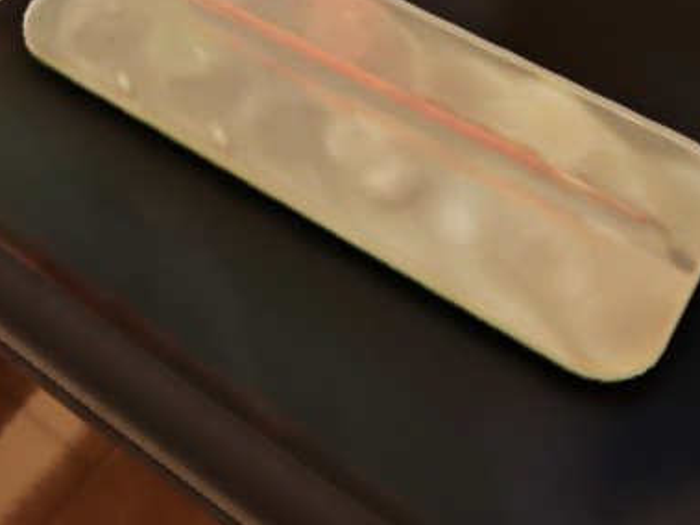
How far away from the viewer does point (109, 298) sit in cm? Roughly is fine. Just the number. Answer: 23
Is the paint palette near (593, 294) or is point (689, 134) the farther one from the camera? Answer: point (689, 134)
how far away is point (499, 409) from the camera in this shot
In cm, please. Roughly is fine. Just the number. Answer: 23
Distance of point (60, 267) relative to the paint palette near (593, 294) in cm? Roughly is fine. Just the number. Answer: 13
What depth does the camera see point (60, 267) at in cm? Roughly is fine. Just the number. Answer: 24
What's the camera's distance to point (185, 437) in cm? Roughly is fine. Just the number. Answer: 22
